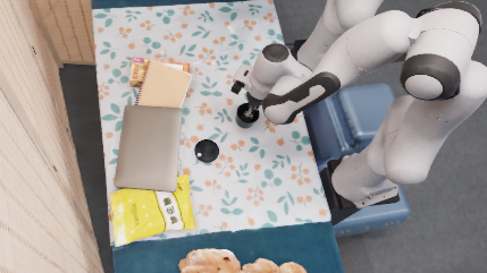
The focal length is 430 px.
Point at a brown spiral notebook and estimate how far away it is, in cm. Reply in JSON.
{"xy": [166, 91], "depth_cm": 147.7}
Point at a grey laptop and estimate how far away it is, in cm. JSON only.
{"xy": [153, 135], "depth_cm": 142.2}
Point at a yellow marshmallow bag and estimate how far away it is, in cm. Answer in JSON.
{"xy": [156, 216], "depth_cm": 133.5}
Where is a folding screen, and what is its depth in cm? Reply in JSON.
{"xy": [13, 237], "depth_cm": 59.8}
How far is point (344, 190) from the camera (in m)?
1.395
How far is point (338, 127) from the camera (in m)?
1.588
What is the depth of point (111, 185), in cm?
139.1
